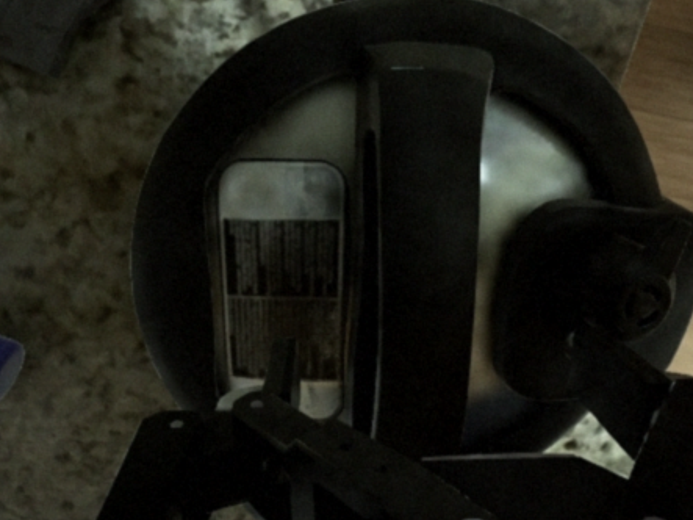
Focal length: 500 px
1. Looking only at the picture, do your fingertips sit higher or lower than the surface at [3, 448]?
higher
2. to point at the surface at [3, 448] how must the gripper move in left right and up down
21.3 centimetres left and 10.3 centimetres down
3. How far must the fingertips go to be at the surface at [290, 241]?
~6.2 centimetres
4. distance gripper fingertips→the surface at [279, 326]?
~6.0 centimetres
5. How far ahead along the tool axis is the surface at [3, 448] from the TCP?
~7.7 centimetres
